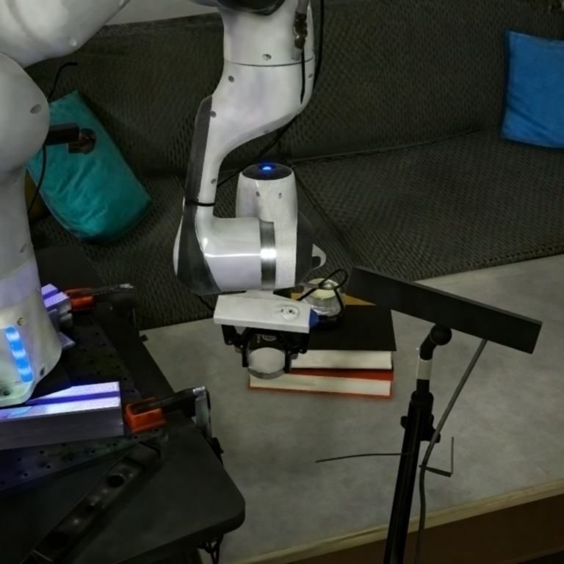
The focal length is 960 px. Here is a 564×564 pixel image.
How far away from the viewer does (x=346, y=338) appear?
1.591 metres

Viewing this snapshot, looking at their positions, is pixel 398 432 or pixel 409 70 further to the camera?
pixel 409 70

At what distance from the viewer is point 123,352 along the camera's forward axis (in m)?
1.241

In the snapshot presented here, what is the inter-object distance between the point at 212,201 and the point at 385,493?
0.531 m

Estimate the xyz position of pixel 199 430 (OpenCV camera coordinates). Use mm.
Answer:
(-97, 174, 1124)

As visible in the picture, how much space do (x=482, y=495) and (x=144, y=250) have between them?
0.886 metres

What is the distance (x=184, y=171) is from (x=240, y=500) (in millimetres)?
1334

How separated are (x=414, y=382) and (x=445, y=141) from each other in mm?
995

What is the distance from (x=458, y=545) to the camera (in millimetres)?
1679

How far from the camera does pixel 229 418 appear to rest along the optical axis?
1.561 metres

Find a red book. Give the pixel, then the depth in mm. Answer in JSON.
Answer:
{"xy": [327, 385], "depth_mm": 1602}

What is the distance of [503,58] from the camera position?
8.008ft

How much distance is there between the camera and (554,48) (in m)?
2.335

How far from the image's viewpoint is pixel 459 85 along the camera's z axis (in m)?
2.420

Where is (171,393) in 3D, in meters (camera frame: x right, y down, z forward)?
(-0.136, 0.136, 1.177)

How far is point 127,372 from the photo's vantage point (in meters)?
1.188

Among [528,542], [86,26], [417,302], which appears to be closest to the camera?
[417,302]

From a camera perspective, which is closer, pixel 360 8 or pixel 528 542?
pixel 528 542
